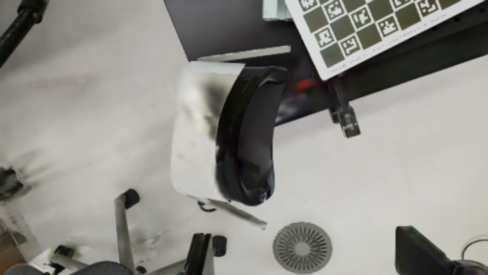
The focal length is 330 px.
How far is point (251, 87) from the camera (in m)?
0.342
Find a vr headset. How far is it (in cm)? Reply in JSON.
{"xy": [237, 95], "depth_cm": 34.3}
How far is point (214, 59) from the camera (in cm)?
36.6
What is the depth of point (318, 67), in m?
0.353
